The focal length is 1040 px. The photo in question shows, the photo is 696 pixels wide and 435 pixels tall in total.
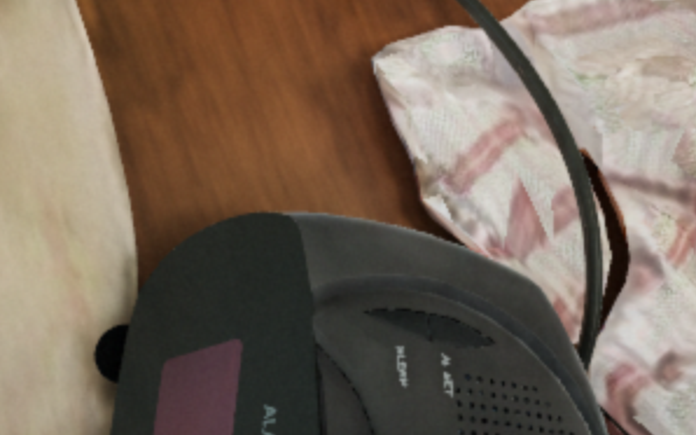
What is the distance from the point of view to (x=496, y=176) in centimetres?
28.8

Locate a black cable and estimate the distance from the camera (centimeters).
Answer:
[594,242], 26.3 centimeters

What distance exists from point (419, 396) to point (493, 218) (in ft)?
0.274

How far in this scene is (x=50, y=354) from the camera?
244mm

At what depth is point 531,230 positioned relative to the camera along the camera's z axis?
289 mm

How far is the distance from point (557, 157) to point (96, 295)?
0.438 ft

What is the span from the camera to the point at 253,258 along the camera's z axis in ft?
0.757

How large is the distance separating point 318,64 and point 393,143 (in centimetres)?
3.2

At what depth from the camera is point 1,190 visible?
0.844 ft

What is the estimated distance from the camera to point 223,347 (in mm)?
226

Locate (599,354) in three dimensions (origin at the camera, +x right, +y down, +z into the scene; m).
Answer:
(0.070, 0.038, 0.288)

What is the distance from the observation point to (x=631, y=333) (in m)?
0.288

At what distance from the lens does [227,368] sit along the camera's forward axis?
22.3 centimetres

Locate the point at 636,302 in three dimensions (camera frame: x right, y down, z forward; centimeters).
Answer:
(8.2, 2.4, 29.2)
